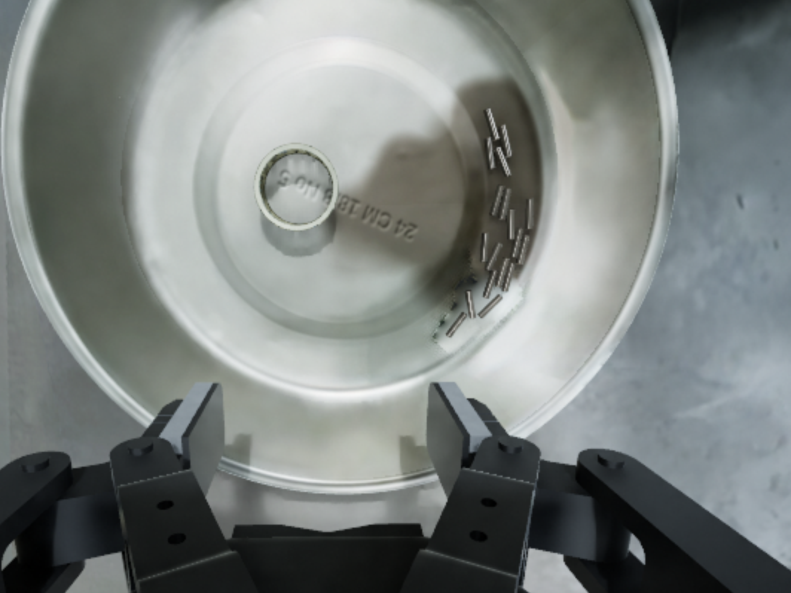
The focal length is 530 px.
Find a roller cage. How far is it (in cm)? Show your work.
Position in the image: (324, 214)
Opposite edges: (276, 148), (315, 225)
Size in the image = sqrt((315 - 276)^2 + (225 - 148)^2) = 86 px
Real size: about 3.3 cm
Distance = focal length * real size / size in the image = 530 * 3.3 / 86 = 20.3 cm
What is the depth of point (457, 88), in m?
0.219
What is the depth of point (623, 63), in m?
0.184
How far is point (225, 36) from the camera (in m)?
0.213
